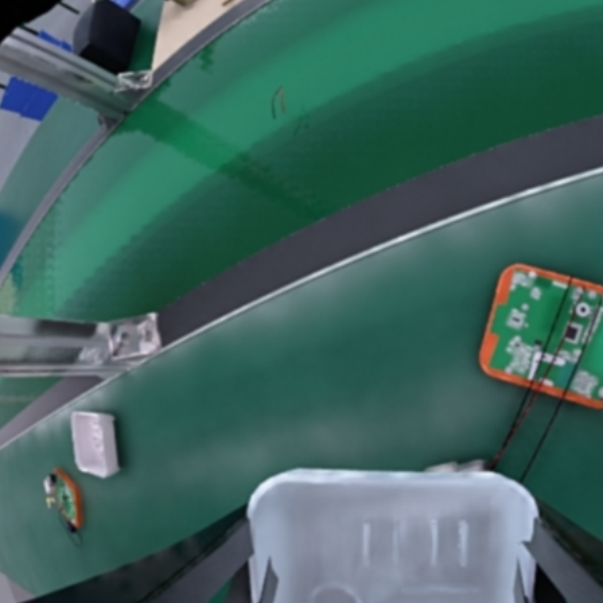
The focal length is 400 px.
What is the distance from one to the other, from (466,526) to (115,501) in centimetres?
43.1

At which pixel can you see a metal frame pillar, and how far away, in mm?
[50,349], 292 mm

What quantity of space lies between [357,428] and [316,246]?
0.124 meters

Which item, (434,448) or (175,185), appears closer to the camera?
(434,448)

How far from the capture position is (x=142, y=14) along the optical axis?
1.955 ft

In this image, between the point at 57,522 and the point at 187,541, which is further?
the point at 57,522

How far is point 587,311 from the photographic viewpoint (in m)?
0.160

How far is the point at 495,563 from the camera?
3.04 inches

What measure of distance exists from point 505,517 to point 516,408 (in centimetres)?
12.5

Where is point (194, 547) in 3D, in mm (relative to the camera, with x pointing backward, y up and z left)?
(-63, -44, 22)

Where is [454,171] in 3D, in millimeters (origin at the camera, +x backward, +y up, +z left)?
(-226, 83, -91)

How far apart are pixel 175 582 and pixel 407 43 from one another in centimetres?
34.3

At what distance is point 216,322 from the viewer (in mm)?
313

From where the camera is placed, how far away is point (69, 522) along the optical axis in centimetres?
44.7

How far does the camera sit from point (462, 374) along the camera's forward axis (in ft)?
0.671

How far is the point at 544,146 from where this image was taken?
0.646ft

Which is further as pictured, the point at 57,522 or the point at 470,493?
the point at 57,522

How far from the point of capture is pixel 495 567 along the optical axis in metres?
0.077
